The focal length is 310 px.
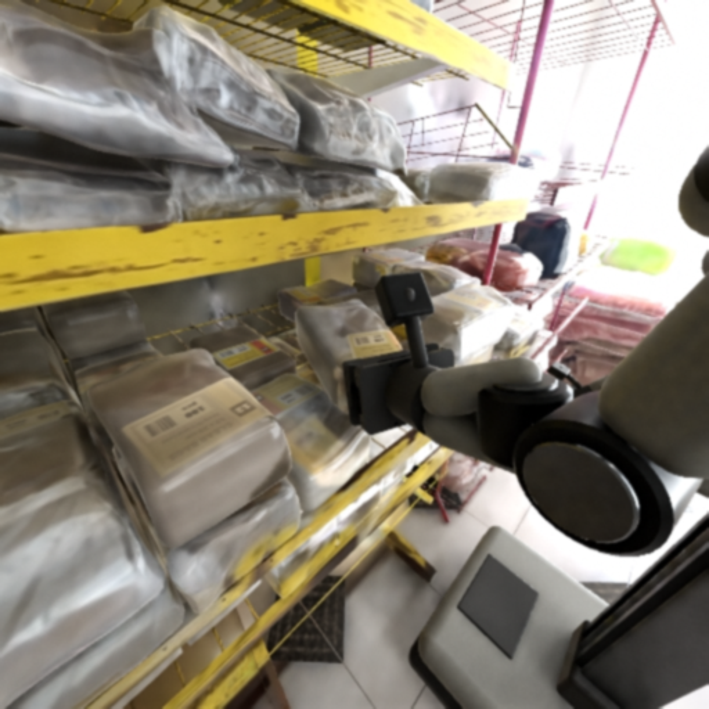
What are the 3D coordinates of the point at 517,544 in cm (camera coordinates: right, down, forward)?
(52.2, 61.1, 99.8)

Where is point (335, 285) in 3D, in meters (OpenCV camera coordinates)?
(-0.050, -0.185, 0.839)

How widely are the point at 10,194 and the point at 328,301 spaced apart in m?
0.572

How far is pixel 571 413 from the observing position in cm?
15.1

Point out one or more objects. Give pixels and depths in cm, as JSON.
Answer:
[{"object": "red rack", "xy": [565, 194], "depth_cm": 77.5}, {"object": "plastic-wrapped pack", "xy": [190, 428], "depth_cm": 24.2}]

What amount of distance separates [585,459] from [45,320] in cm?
81.4

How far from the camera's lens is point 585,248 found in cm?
114.8

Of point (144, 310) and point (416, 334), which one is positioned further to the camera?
point (144, 310)

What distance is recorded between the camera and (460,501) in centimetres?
134.5

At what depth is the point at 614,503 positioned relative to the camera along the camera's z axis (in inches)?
5.08

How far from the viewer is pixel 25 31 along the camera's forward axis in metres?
0.186

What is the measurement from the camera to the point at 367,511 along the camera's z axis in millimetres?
576

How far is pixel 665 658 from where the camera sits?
0.540m

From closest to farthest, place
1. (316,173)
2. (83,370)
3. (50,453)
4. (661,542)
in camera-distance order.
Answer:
(661,542) → (50,453) → (316,173) → (83,370)

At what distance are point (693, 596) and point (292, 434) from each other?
66.2 centimetres

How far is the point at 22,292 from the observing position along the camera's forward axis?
0.661ft

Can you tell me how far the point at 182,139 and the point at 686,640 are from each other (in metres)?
0.952

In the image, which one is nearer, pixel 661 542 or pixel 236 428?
pixel 661 542
